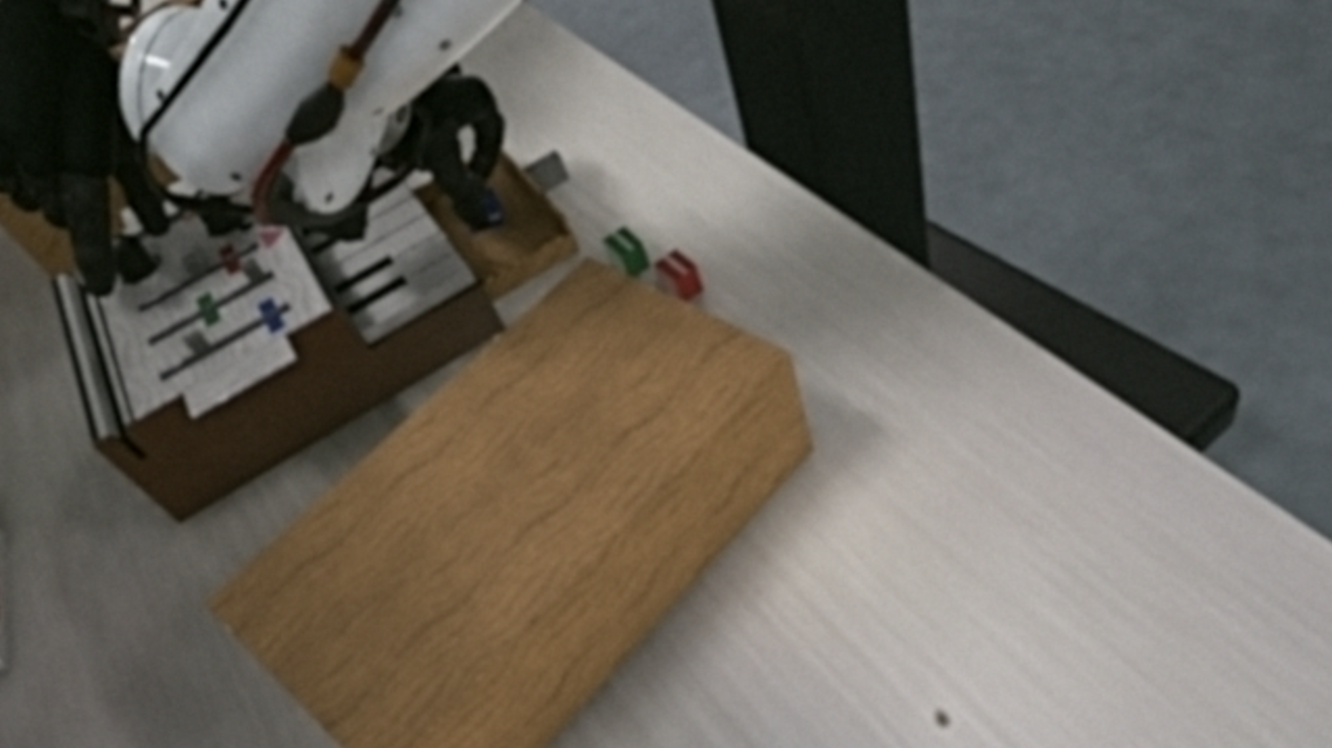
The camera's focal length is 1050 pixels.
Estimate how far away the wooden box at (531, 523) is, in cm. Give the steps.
Physical size ≈ 26.6 cm
Edge pixels: (325, 730), (731, 324)
Apparent size = √((731 - 325)² + (730 - 324)²) = 574 px
Distance from the camera = focal length · physical size / apparent size = 1050 · 26.6 / 574 = 48.7 cm
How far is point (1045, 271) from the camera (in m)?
1.615
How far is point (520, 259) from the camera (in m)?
0.719
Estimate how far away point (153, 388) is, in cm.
60.5
